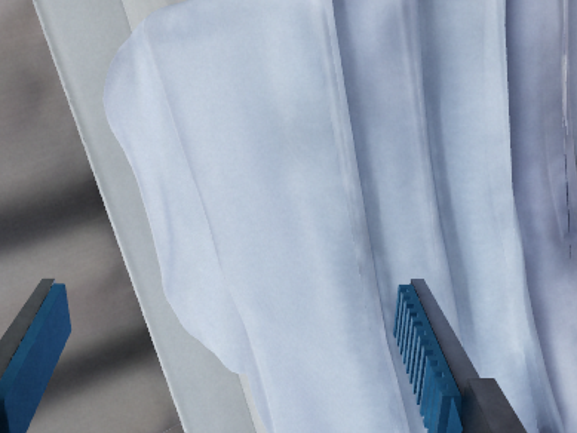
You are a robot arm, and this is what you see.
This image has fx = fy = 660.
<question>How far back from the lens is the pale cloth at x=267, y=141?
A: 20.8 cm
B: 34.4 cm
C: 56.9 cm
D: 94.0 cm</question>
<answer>A: 20.8 cm</answer>
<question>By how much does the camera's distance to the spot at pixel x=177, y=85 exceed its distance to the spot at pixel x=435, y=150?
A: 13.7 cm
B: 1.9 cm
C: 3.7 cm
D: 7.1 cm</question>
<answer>D: 7.1 cm</answer>
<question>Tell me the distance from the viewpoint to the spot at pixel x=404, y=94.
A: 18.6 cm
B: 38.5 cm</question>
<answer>A: 18.6 cm</answer>
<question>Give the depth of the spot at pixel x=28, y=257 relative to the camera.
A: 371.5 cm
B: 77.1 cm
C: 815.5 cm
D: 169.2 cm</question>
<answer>B: 77.1 cm</answer>
